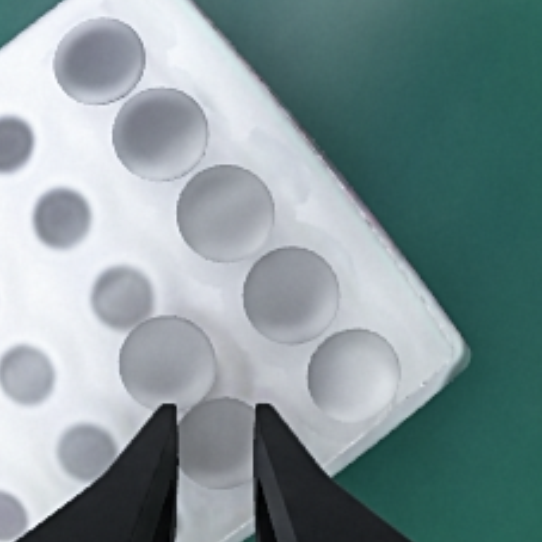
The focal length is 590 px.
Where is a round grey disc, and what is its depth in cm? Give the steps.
Pixel: (220, 462)
Endpoints: (179, 442), (253, 442)
Size in the image = 253 − 179 = 74 px
Real size ≈ 1.5 cm
Distance from the camera = focal length × real size ÷ size in the image = 590 × 1.5 ÷ 74 = 12.0 cm
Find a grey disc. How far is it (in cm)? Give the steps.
Pixel: (242, 218)
Endpoints: (225, 164), (225, 262)
Size in the image = 262 − 164 = 98 px
Real size ≈ 2.0 cm
Distance from the camera = focal length × real size ÷ size in the image = 590 × 2.0 ÷ 98 = 12.0 cm
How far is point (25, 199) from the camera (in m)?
0.12
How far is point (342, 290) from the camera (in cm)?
11.9
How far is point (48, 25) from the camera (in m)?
0.12
